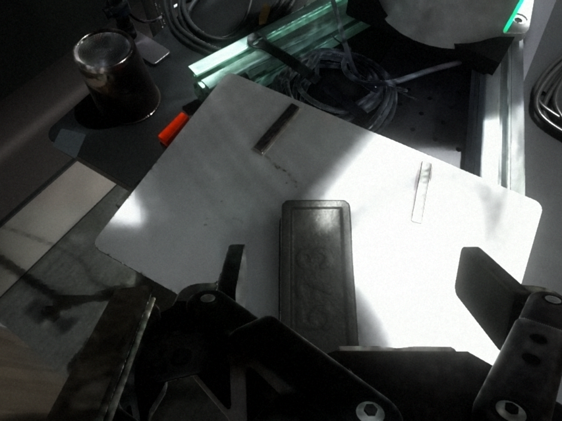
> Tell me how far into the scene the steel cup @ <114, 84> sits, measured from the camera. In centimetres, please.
37.5
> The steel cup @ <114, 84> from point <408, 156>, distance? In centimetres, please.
28.0
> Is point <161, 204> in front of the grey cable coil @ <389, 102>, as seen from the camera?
yes
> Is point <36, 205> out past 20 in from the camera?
yes
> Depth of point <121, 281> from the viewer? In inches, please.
49.7
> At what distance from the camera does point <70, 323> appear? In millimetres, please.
1202
